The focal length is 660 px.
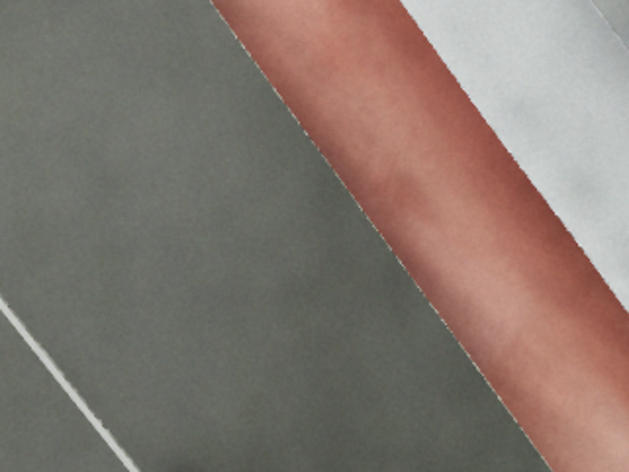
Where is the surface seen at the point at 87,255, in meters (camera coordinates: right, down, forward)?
(-0.031, 0.003, 0.090)

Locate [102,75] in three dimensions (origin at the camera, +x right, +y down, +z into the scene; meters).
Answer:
(-0.029, -0.021, 0.093)

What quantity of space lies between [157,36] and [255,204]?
2.7cm

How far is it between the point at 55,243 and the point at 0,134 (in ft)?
0.053

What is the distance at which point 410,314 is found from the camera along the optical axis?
0.312ft

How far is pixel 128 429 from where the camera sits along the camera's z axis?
8.8cm

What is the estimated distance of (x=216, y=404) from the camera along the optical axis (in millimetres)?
90

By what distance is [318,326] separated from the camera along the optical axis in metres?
0.093

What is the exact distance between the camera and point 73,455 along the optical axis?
86 mm

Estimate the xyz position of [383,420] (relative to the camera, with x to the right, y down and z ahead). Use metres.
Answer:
(0.010, 0.027, 0.093)

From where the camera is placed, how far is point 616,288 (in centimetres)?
8.3

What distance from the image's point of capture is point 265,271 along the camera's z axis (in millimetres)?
93

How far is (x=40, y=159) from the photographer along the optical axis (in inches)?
3.57

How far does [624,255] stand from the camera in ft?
0.271

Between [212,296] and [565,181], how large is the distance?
1.93 inches
